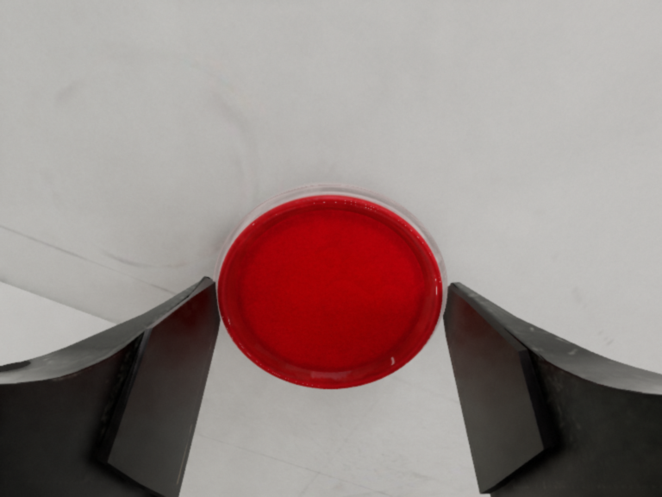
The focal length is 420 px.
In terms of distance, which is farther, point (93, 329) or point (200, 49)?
point (93, 329)

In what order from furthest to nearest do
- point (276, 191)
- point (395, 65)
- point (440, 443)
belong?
point (440, 443) → point (276, 191) → point (395, 65)

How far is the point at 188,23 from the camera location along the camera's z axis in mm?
140

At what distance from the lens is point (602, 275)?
18.7cm

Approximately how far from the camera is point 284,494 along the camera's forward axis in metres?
0.271

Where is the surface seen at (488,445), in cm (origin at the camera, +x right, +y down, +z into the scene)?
(4.1, 5.2, 11.0)

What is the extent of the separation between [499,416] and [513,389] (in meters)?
0.013

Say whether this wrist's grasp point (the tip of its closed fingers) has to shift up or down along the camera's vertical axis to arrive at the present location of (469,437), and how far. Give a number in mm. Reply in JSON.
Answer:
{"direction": "down", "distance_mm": 46}

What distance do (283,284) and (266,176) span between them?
0.048 m

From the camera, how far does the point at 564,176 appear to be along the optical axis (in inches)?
6.50

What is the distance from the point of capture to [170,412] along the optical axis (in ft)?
0.354

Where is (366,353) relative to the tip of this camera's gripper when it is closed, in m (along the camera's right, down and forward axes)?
(0.014, 0.029, 0.010)

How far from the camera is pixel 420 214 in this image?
17.4 cm

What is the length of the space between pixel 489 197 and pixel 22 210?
0.193 m

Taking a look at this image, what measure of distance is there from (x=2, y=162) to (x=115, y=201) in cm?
4.4

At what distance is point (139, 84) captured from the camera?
0.150m

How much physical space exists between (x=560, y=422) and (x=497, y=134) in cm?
11.1

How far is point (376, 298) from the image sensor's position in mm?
145

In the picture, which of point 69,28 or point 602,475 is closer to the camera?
point 602,475

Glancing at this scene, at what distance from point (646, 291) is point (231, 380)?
8.11 inches

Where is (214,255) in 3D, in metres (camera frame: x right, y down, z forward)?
(-0.052, 0.003, 0.184)

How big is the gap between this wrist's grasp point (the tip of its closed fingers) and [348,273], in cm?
0.8

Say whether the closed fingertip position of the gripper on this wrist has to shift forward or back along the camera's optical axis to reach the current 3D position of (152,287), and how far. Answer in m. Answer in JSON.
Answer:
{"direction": "forward", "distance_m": 0.048}

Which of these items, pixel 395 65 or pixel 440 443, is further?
pixel 440 443

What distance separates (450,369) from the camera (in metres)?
0.216

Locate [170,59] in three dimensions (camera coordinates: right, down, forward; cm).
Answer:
(-5.6, -6.6, 14.6)

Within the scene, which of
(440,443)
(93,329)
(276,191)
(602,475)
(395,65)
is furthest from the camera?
(440,443)
